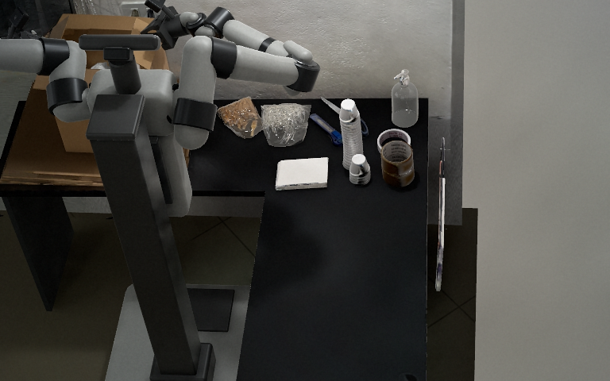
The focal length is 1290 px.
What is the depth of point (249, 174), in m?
3.517
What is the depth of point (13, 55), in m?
2.929
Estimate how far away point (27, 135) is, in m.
3.669
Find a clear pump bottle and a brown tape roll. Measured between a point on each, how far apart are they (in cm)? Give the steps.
Clear pump bottle: at (404, 105), depth ~ 352.1 cm
Brown tape roll: at (395, 149), depth ~ 344.9 cm
Difference across the image ~ 12.5 cm
Depth difference = 352.1 - 344.9 = 7.2 cm
Distance = sqrt(difference across the image**2 + depth difference**2) = sqrt(12.5**2 + 7.2**2) = 14.4 cm
